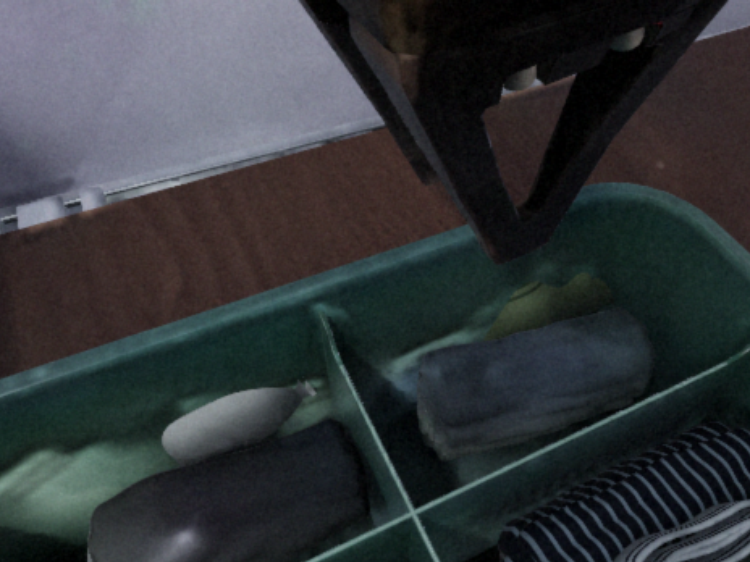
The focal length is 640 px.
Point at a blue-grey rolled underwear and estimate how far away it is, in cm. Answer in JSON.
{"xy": [561, 357], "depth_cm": 20.5}
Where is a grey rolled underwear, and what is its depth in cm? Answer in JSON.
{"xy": [230, 532], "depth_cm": 17.5}
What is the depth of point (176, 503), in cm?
17.2
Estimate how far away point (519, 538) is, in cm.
17.5
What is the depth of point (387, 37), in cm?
9.0
